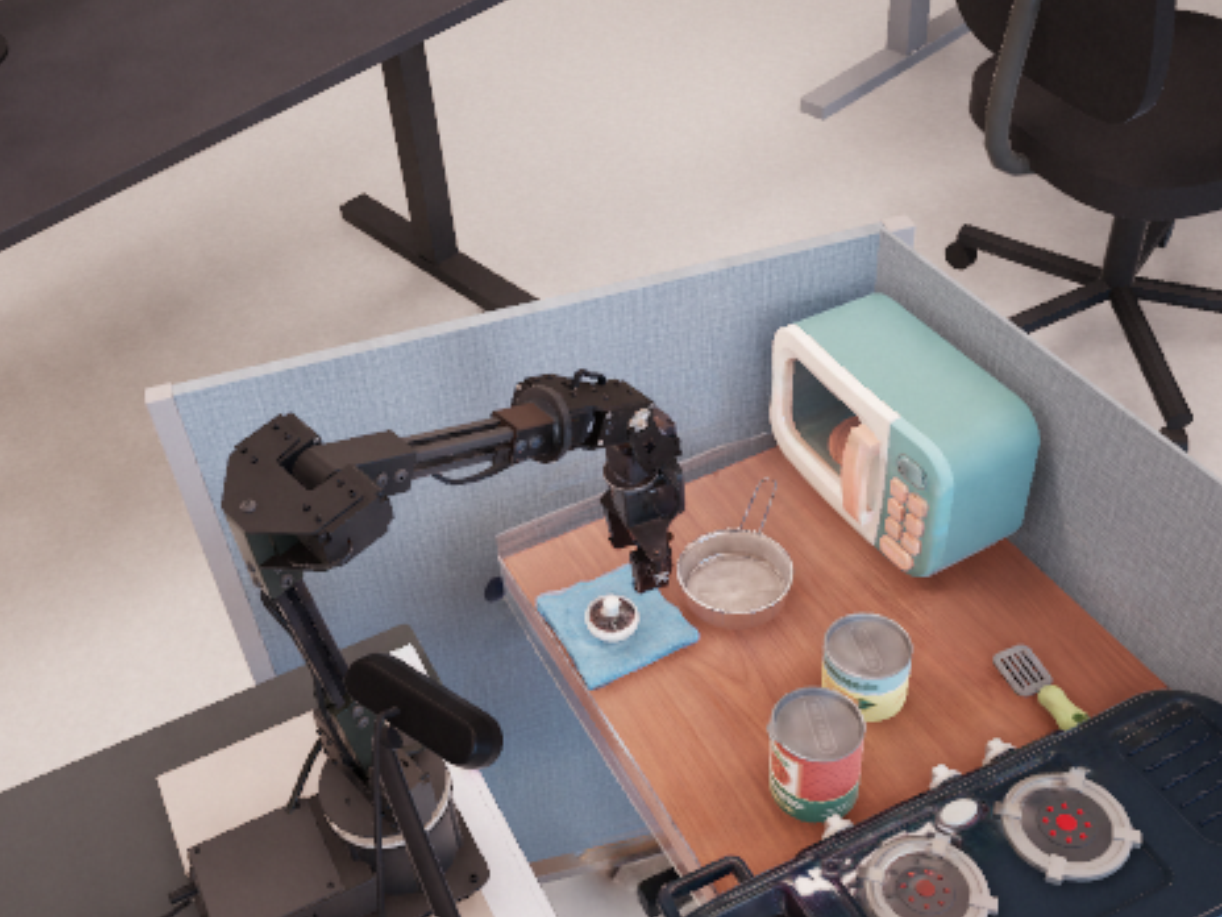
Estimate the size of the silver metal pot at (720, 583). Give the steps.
Physical size ≈ 10.0 cm
Opposite edges: (687, 603), (786, 551)
Apparent size = √((786 - 687)² + (603 - 551)²) = 112 px
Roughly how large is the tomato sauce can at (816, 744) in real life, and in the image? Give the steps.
Physical size ≈ 9.8 cm
Opposite edges: (816, 688), (816, 821)
Apparent size = 821 - 688 = 133 px
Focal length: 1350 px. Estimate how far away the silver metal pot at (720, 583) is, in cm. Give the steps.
Distance from the camera = focal length × physical size / apparent size = 1350 × 10.0 / 112 = 120.5 cm
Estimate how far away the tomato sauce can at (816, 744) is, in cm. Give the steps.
Distance from the camera = focal length × physical size / apparent size = 1350 × 9.8 / 133 = 99.5 cm
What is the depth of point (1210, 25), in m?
2.179
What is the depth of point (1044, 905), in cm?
89.1
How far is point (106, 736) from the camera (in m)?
2.085
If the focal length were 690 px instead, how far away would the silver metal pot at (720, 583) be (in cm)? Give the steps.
Distance from the camera = focal length × physical size / apparent size = 690 × 10.0 / 112 = 61.6 cm
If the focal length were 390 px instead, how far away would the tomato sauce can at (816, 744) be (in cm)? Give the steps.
Distance from the camera = focal length × physical size / apparent size = 390 × 9.8 / 133 = 28.7 cm
